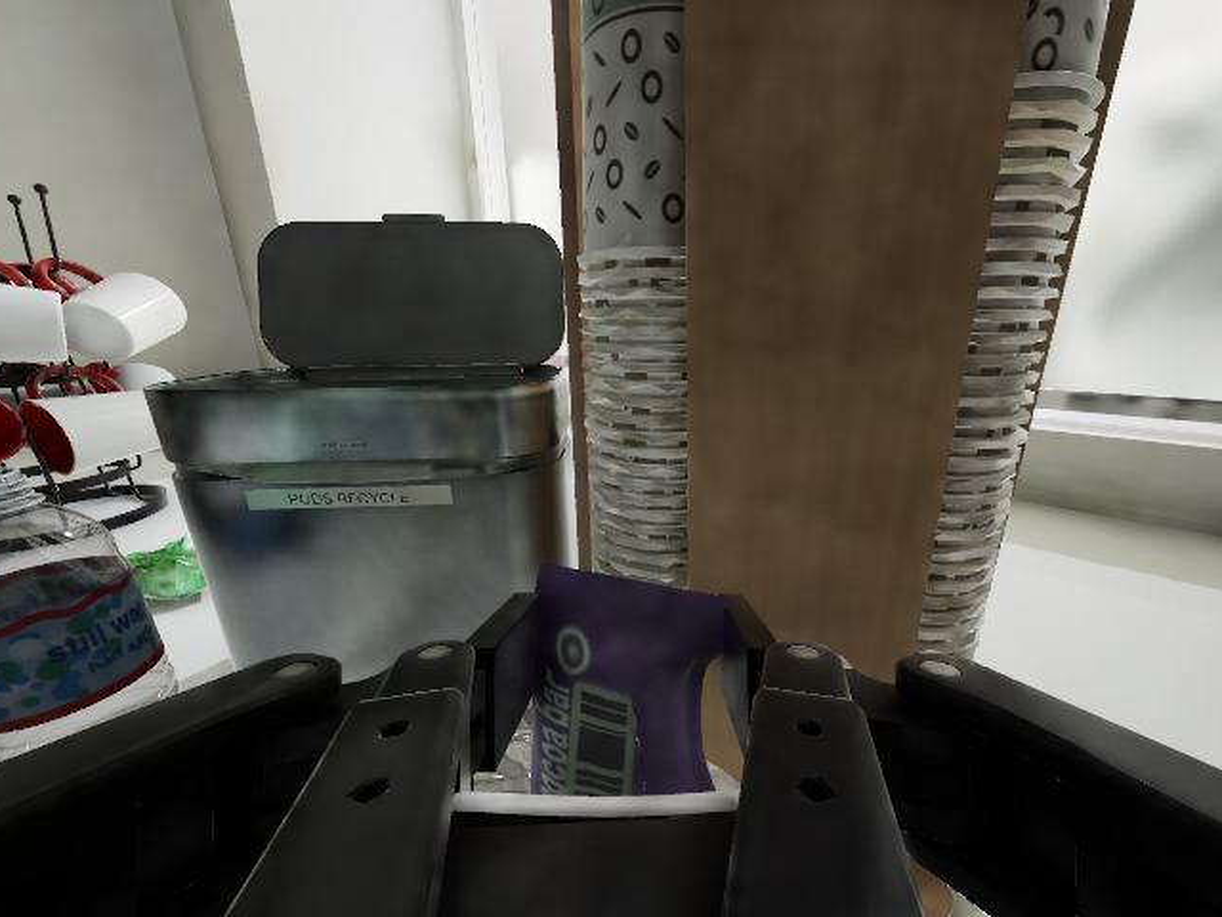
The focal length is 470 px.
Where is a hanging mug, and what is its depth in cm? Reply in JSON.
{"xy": [115, 327], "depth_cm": 56.0}
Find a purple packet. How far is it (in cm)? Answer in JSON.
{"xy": [592, 715], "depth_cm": 10.1}
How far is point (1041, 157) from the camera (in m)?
0.155
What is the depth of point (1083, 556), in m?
0.516
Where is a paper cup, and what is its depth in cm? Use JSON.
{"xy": [1083, 29], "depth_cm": 14.6}
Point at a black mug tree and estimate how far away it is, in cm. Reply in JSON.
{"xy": [73, 488], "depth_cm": 57.5}
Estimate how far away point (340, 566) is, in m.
0.296
